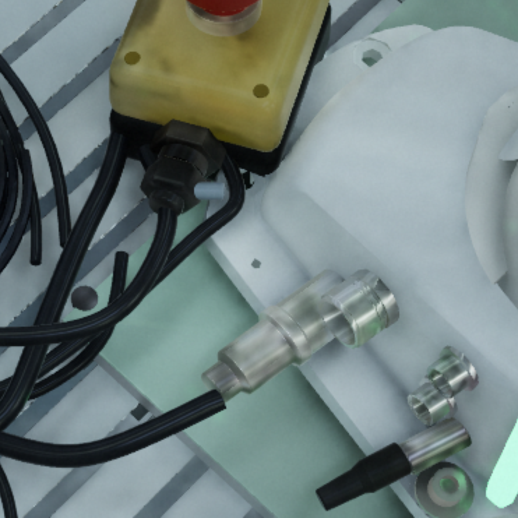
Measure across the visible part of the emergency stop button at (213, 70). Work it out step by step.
True span: about 7.8 cm
Edges: (122, 34), (300, 105)
Apparent span = sqrt((300 - 122)^2 + (105 - 34)^2) = 192 px
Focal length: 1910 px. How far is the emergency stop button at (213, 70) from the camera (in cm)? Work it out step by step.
Depth = focal length * true span / apparent span = 1910 * 7.8 / 192 = 77.6 cm
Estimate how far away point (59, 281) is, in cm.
73.6
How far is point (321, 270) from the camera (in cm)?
73.0
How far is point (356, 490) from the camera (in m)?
0.694
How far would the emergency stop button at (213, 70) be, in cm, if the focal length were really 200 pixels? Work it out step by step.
Depth = focal length * true span / apparent span = 200 * 7.8 / 192 = 8.1 cm
